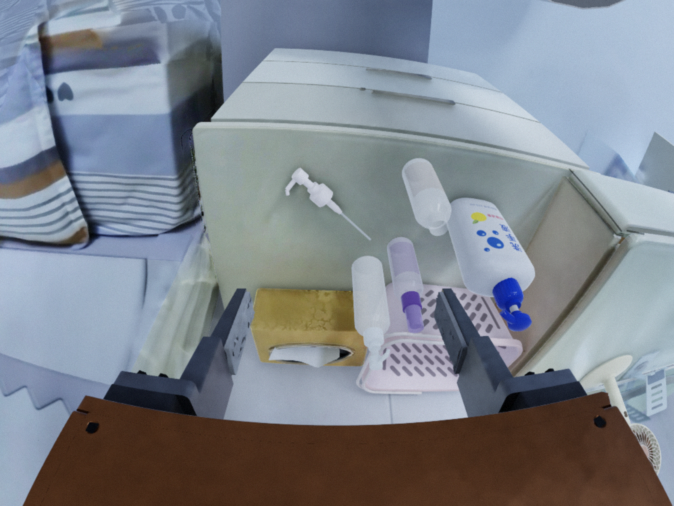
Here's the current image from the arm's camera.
Q1. Distance of the small translucent bottle located at (431, 211) from the lens? [cm]
A1. 32.6

Q2. Which of these is closer to the viewer: the tall translucent bottle located at (374, 305) or the nightstand drawer located at (288, 72)?
A2. tall translucent bottle

Q3. distance camera the large white soap bottle located at (482, 230)
[cm]
A3. 37.2

